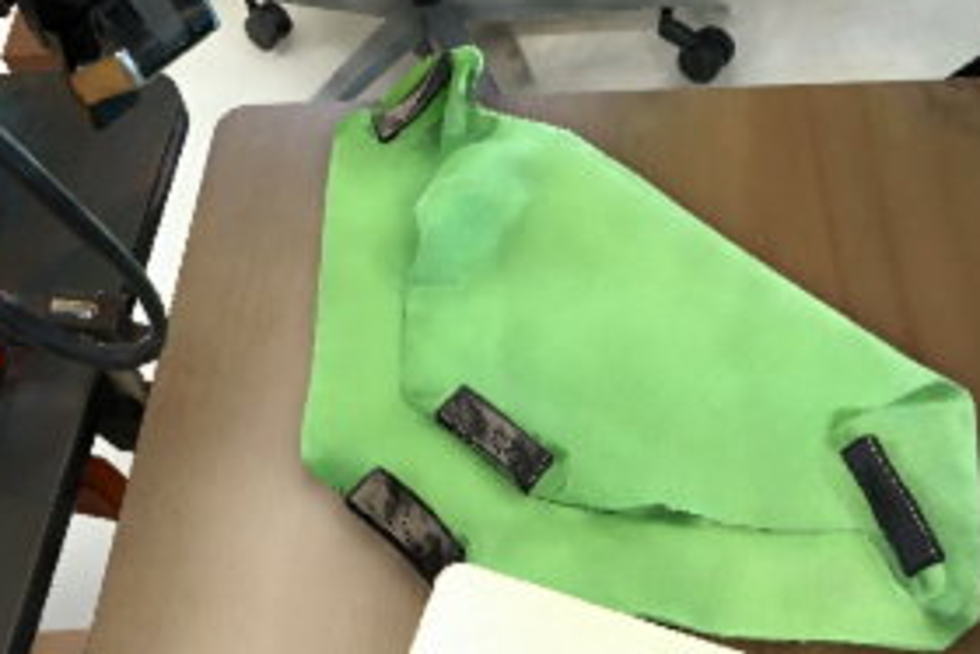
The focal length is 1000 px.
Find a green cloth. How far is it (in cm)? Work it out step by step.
Location: (509, 417)
Opposite edges: (325, 227), (931, 650)
Apparent span = √((931 - 325)² + (650 - 227)²) = 739 px
Actual span ≈ 28.2 cm
Distance from the camera = focal length × actual span / apparent span = 1000 × 28.2 / 739 = 38.2 cm
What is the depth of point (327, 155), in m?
0.481
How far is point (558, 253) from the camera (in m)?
0.421
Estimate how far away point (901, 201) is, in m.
0.416
